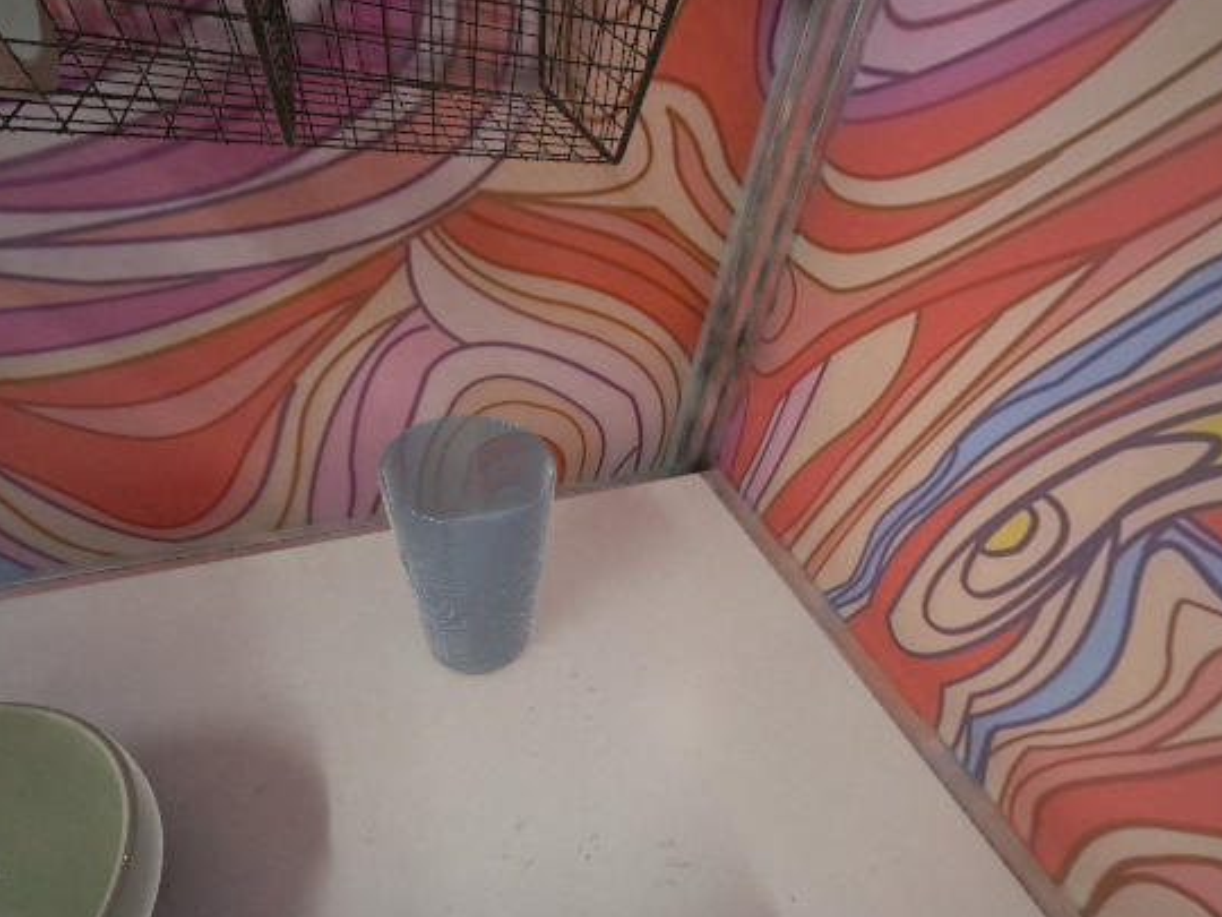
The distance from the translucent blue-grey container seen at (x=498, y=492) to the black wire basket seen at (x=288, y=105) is 18.5 cm.
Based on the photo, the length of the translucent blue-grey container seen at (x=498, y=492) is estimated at 15.2 cm.
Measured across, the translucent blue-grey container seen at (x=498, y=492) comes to 7.0 cm.
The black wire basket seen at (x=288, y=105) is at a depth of 19.3 cm.
